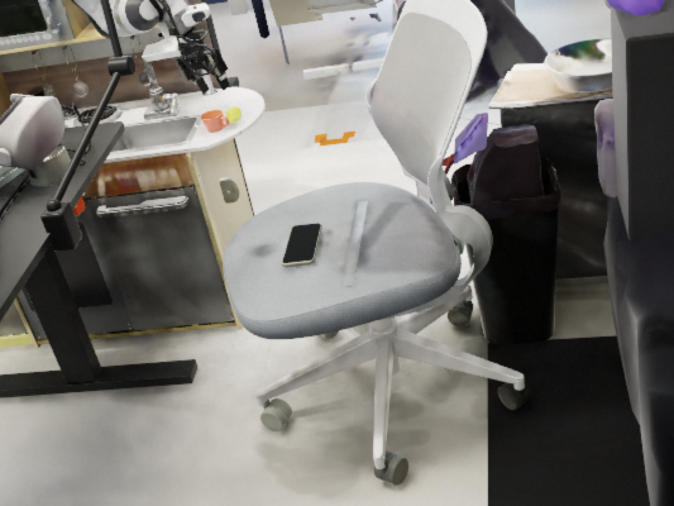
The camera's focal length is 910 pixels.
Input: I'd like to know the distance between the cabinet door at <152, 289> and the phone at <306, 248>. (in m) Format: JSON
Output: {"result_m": 0.73}
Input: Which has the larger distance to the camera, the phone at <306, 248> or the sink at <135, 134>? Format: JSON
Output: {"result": "sink"}
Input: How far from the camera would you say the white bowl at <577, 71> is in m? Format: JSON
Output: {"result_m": 2.25}
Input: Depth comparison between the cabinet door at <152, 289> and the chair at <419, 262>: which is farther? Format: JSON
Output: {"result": "cabinet door"}
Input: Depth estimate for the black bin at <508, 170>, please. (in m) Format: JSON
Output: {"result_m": 2.06}
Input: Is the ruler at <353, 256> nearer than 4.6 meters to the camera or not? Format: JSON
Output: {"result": true}
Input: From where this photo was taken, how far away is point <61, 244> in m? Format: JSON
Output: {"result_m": 1.72}
